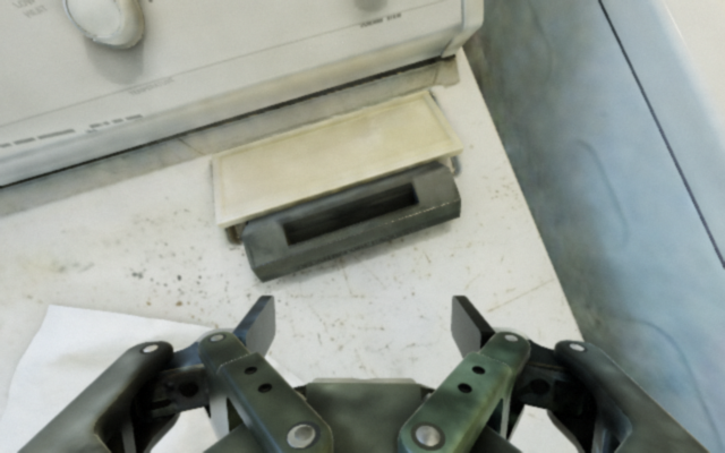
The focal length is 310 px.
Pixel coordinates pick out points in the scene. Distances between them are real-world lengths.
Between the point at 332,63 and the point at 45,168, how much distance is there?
279 mm

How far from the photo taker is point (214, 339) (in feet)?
0.34

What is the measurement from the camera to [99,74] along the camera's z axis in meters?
0.22

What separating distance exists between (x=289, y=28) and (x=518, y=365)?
256mm

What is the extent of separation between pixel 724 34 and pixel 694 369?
0.27 meters

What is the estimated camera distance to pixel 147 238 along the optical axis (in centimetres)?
28.5

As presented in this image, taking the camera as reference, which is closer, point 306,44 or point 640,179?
point 306,44

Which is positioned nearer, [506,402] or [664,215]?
[506,402]

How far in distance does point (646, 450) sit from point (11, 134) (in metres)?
0.38

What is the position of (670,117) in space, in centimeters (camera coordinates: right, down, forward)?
(23.7, -8.4, 24.0)

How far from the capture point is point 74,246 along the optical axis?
0.929 feet

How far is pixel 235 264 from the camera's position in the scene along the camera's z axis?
0.923ft

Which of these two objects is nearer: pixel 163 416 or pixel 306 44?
pixel 163 416

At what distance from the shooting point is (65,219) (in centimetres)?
28.7

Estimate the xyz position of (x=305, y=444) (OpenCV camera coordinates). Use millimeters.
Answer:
(-11, 42, 61)

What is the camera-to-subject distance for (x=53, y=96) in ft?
0.73

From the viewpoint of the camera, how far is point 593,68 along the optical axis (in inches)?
11.46
